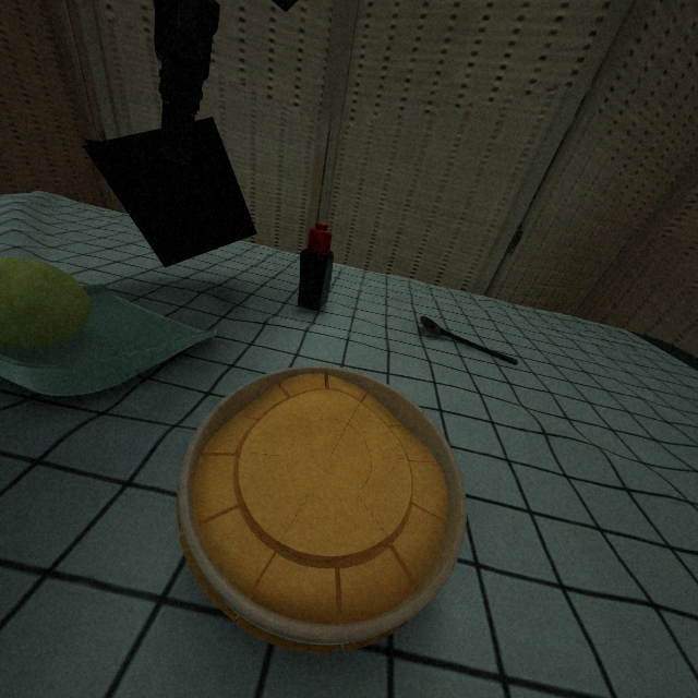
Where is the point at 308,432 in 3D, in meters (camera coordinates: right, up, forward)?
(-0.020, -0.040, 0.127)

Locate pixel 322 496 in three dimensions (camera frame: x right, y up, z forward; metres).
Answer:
(-0.011, -0.059, 0.104)

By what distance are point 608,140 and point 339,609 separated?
2.740 ft

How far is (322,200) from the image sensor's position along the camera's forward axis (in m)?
0.702

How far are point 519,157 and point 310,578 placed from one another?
0.699 meters

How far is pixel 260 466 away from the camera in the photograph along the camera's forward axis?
10.8 centimetres

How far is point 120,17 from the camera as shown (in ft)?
1.626

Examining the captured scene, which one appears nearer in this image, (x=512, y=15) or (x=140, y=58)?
(x=512, y=15)

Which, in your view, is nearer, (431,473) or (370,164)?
(431,473)

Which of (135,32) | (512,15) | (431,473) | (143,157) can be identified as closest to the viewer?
(431,473)

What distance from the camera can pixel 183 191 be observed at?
0.246 m

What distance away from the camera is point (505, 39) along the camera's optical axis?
452mm

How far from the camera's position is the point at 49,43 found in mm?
735

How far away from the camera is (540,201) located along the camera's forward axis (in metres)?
0.518

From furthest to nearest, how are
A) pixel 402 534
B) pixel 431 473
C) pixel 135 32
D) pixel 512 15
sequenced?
pixel 135 32 > pixel 512 15 > pixel 431 473 > pixel 402 534

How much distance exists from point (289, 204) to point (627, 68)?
27.11 inches

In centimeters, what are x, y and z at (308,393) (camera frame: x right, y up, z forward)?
(-2.3, -2.4, 14.4)

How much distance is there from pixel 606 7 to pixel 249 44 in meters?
0.621

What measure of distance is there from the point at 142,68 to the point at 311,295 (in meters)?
0.658

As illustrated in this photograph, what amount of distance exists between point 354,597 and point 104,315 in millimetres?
303

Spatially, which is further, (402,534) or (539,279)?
(539,279)

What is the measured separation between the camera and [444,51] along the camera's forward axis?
19.36 inches

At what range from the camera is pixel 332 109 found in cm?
60.8
